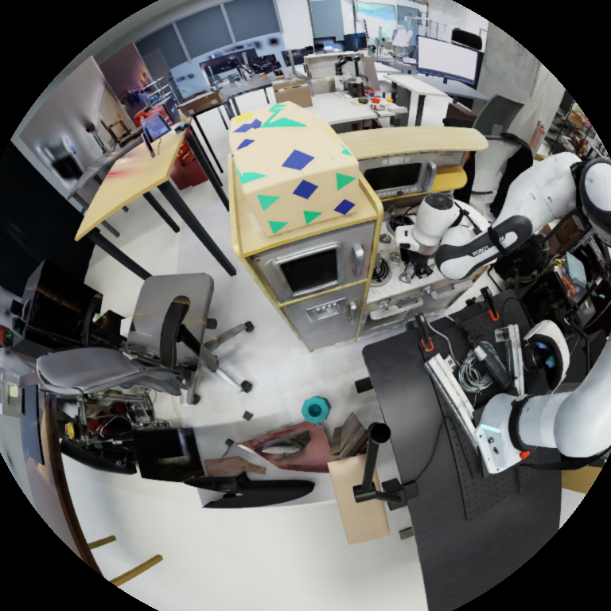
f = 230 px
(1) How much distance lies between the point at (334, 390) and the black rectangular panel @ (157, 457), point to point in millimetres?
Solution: ~1355 mm
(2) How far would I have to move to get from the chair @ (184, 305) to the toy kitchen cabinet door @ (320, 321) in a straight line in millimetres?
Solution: Looks like 490 mm.
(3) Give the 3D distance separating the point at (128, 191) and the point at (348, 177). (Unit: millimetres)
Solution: roughly 1079 mm
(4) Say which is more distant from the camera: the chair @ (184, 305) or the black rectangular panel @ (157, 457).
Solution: It would be the black rectangular panel.
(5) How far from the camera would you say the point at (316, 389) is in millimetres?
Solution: It's 1250 mm away.
